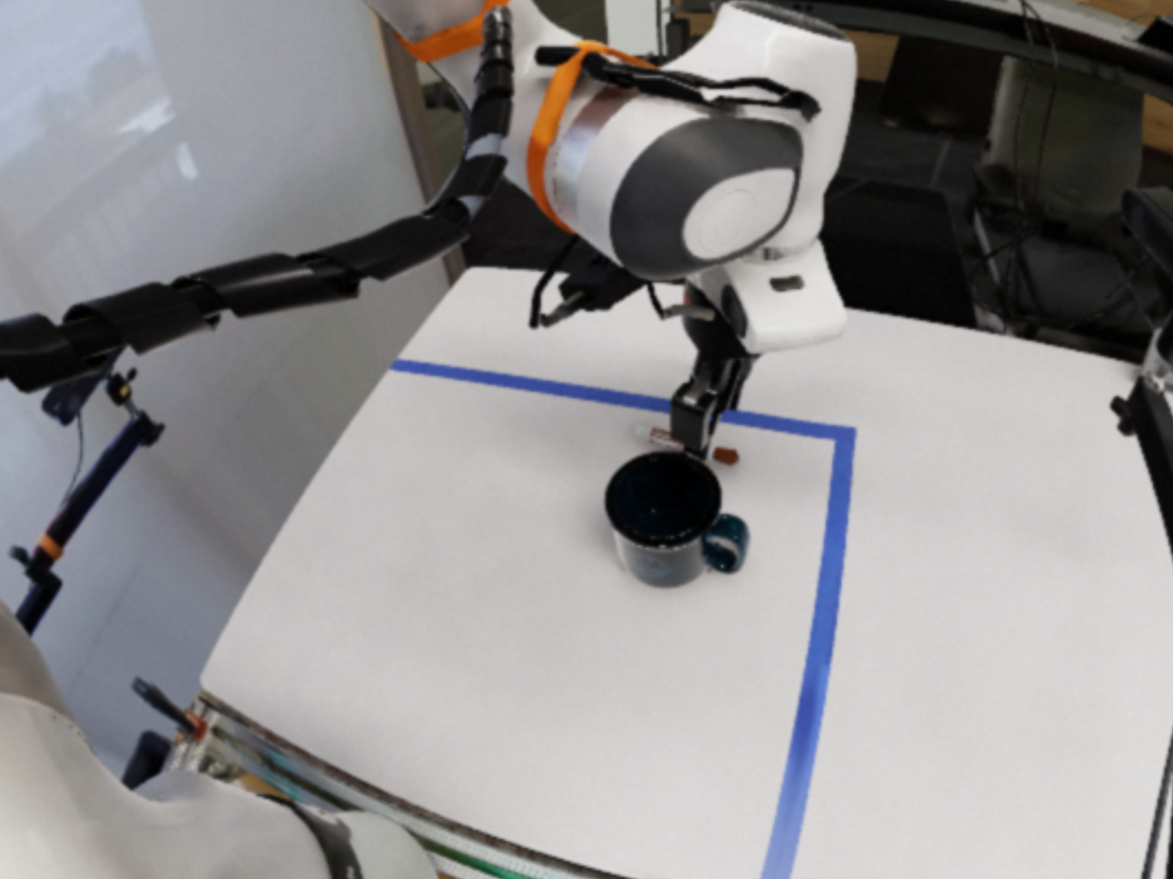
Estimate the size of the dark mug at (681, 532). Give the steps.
Physical span ≈ 12.8 cm
Opposite edges: (655, 451), (696, 580)
Span in pixels = √((696 - 655)² + (580 - 451)²) = 135 px
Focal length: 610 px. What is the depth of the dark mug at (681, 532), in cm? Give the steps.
Depth = focal length × physical span / span in pixels = 610 × 12.8 / 135 = 57.8 cm
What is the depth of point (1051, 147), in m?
1.29
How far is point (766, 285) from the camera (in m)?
0.34
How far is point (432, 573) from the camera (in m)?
0.59
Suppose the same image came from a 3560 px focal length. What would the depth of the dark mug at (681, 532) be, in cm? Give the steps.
Depth = focal length × physical span / span in pixels = 3560 × 12.8 / 135 = 337.5 cm
